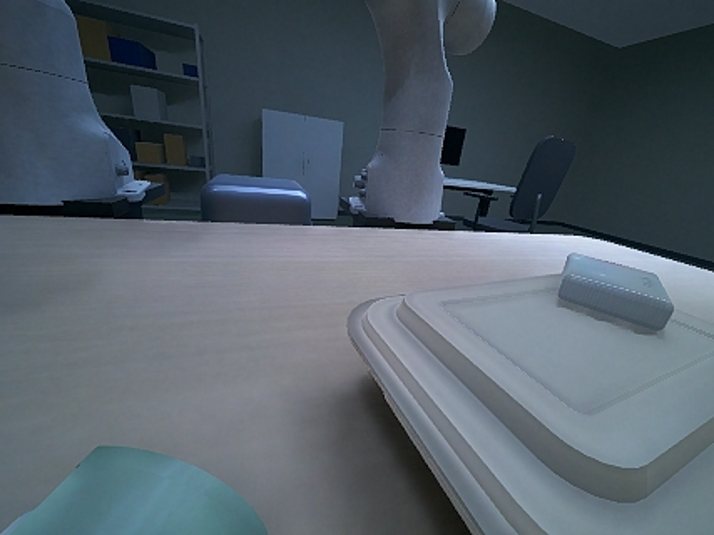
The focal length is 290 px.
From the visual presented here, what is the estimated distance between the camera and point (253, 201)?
0.576 m

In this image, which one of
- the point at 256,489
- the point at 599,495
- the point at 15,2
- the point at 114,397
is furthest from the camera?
the point at 15,2

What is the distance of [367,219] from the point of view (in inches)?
18.64

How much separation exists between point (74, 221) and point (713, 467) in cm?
51.0

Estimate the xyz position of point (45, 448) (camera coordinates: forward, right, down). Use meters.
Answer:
(0.110, -0.108, 0.063)

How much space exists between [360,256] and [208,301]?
0.555 ft

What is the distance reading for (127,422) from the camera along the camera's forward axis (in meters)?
0.122

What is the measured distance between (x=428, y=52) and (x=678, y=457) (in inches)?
19.22

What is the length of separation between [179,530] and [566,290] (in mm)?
157

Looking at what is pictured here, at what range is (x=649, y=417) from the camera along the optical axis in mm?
71

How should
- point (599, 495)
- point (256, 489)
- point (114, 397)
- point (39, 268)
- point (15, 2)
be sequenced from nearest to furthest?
point (599, 495), point (256, 489), point (114, 397), point (39, 268), point (15, 2)

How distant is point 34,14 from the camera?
0.325 m

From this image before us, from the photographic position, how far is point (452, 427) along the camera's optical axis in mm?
75

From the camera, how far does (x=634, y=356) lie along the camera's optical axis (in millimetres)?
99

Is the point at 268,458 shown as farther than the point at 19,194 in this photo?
No

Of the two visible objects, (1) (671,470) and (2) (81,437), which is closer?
(1) (671,470)

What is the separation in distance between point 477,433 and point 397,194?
1.446 feet

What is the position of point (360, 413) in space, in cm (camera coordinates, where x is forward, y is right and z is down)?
(13.2, 0.2, 6.6)

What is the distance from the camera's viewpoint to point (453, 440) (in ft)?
0.240

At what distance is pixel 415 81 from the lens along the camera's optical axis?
0.425m

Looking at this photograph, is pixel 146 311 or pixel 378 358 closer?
pixel 378 358

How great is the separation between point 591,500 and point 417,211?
0.453 metres

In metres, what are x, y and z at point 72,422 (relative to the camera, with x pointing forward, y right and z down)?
(0.120, -0.108, 0.059)
